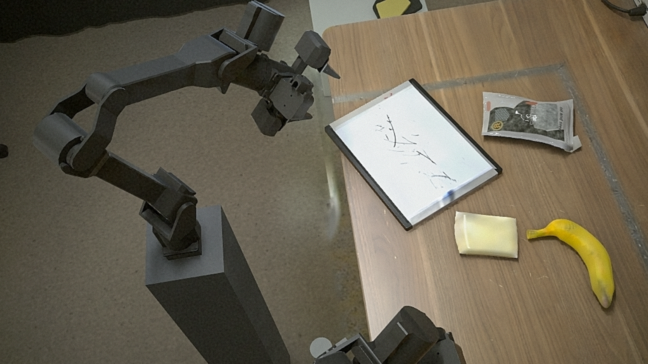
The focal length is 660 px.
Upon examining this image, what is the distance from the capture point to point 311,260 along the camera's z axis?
2.115 meters

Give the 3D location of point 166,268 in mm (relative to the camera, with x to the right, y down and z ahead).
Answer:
(-279, 153, 1169)

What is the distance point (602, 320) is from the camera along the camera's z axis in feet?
3.394

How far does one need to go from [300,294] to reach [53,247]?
874 mm

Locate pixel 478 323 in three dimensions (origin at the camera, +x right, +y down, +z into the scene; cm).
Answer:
(24.6, 22.5, 105.3)

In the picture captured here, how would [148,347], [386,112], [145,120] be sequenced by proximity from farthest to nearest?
[145,120] > [148,347] > [386,112]

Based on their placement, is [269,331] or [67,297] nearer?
[269,331]

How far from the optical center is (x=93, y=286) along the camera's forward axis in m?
2.146

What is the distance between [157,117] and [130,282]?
0.681 m

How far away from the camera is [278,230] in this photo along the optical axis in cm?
218.7

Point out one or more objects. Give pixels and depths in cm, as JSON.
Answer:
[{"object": "small whiteboard", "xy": [444, 165], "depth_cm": 121.0}, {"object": "yellow banana", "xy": [574, 235], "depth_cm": 108.5}, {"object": "package", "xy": [498, 122], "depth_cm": 122.8}]

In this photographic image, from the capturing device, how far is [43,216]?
2318mm

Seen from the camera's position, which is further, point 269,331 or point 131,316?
point 131,316

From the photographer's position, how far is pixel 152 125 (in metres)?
2.494

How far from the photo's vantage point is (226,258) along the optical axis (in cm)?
119.4

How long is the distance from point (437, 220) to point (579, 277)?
0.249 m

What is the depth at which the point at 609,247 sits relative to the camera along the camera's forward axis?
1100 mm

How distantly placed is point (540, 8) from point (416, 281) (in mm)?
693
